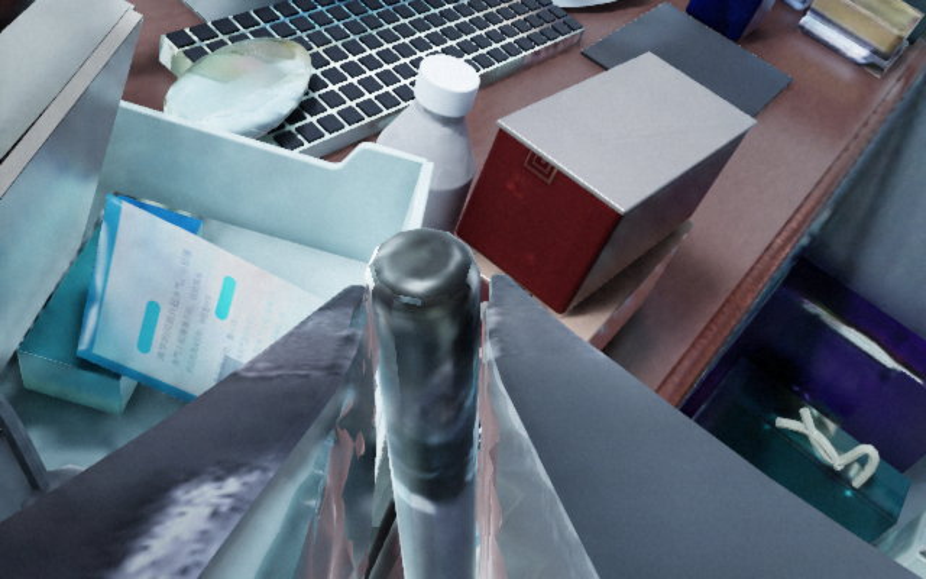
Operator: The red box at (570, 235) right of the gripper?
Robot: yes
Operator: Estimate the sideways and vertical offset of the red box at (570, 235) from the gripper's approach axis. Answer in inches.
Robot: right by 2.2 in, down by 5.4 in
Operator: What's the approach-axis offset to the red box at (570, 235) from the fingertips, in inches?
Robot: around 12.3 in
